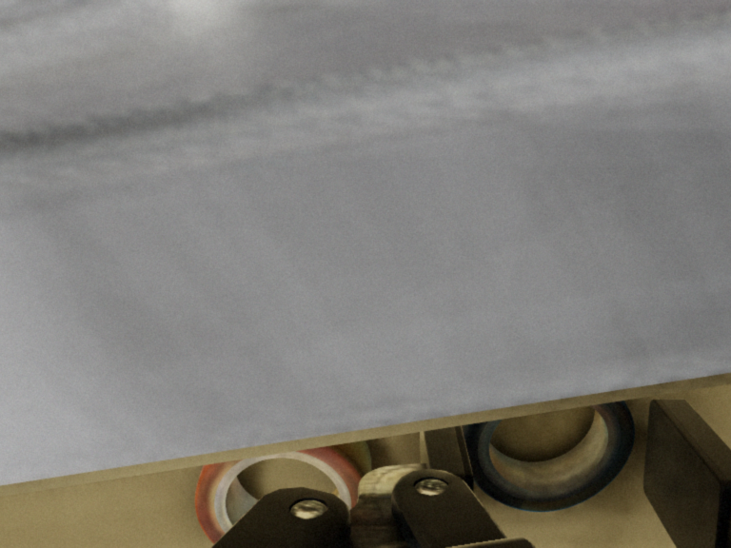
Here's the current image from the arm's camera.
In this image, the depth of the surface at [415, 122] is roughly 1.4 in.
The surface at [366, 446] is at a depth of 7.1 in.
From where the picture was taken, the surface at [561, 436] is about 7.2 in away.
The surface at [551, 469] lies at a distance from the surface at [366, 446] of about 1.7 in.
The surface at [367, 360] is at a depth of 1.6 in.
